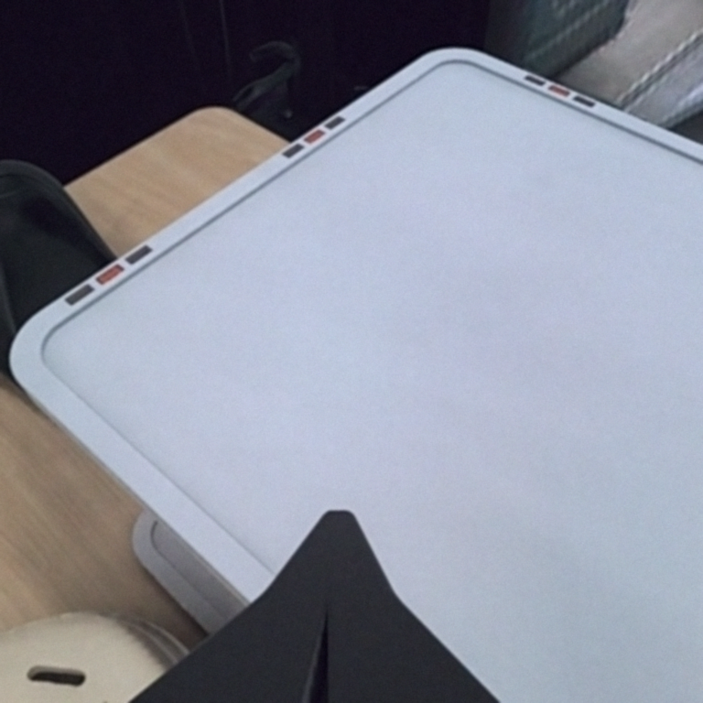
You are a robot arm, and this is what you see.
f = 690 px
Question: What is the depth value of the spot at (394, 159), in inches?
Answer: 11.5 in

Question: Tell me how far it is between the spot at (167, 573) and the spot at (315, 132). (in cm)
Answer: 22.5 cm

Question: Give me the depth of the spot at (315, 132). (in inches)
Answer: 11.9 in

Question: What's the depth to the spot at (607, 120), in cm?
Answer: 30.6 cm

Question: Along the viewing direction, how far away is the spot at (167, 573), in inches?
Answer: 13.6 in

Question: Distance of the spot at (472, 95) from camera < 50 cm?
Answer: Yes

